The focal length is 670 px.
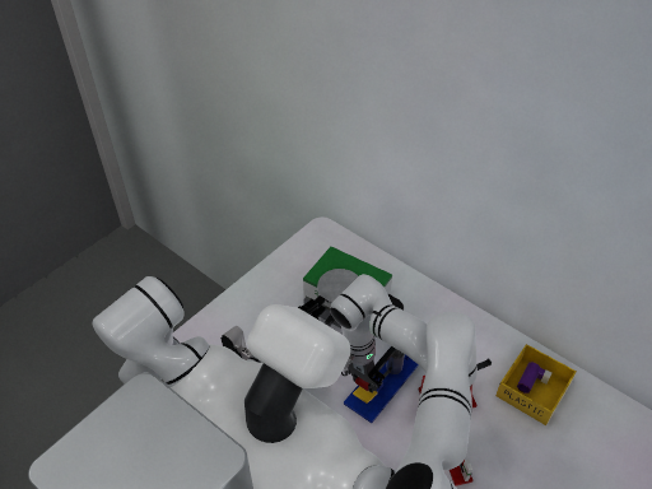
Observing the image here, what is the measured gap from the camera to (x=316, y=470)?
0.84 meters

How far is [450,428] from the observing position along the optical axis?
81.7 cm

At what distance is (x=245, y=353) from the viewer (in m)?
1.40

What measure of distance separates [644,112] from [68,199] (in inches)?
84.43

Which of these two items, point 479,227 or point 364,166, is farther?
point 364,166

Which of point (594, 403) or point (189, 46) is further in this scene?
point (189, 46)

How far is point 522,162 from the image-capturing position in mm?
1313

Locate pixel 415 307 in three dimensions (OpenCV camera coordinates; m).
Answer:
(0.221, 0.155, 1.645)

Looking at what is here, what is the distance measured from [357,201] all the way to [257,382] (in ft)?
3.12

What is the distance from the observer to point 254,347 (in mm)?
849

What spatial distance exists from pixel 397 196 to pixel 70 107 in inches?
54.98

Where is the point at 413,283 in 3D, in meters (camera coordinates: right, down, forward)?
(0.222, 0.099, 1.698)

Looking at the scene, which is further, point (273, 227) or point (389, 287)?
point (273, 227)

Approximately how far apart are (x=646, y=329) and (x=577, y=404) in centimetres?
23.4

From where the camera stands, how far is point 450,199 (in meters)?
1.51

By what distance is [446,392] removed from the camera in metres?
0.86

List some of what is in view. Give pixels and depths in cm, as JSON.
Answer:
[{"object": "bin", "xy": [543, 400], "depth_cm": 146.2}]

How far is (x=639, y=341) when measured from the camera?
1.37 meters
